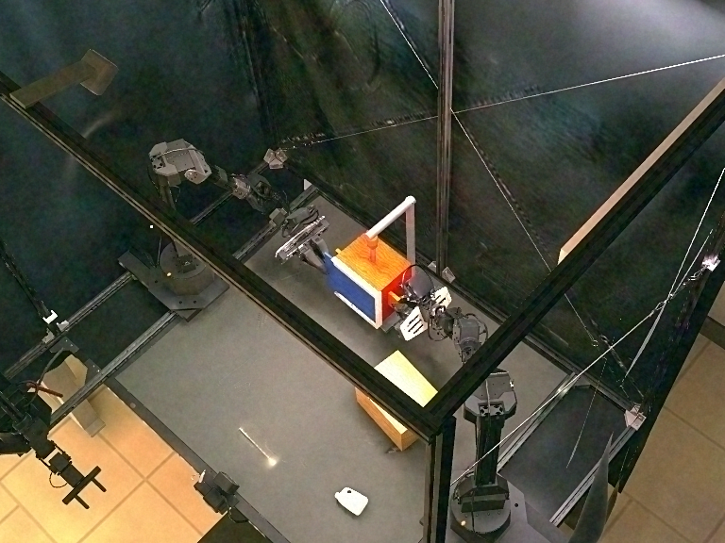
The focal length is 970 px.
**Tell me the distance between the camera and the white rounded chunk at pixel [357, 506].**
2.12 meters

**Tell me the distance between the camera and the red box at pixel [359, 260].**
2.25 meters

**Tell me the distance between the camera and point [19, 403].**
2.19 meters

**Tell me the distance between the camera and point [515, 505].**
2.09 meters

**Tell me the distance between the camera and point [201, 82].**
2.29 meters

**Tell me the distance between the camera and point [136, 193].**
1.02 meters

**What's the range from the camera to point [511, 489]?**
2.12 meters

